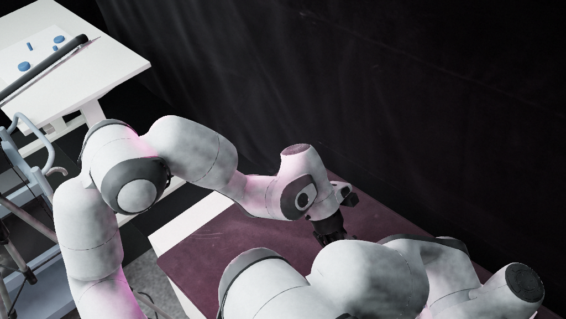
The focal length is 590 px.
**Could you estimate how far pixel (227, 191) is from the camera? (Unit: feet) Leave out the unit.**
4.3

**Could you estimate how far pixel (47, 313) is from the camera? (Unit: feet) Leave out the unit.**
8.1

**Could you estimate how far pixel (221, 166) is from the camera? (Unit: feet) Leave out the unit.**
3.7

